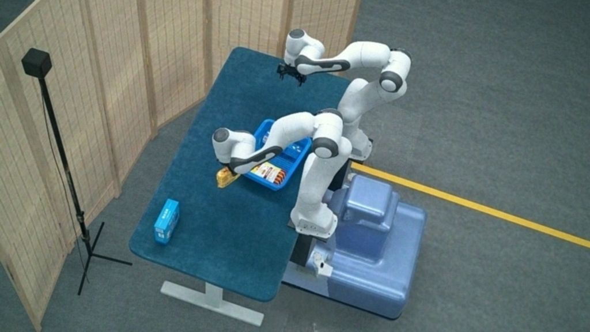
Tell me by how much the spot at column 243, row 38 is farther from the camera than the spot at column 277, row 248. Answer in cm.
~85 cm
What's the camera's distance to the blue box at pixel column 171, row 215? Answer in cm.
~311 cm
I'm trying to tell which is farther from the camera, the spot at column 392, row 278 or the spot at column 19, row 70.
The spot at column 392, row 278
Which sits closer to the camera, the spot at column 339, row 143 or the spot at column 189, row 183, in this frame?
The spot at column 339, row 143
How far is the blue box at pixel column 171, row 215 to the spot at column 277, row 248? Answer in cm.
~51 cm
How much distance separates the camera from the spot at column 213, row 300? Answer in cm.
~371 cm
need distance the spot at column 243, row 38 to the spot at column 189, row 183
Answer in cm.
~110 cm
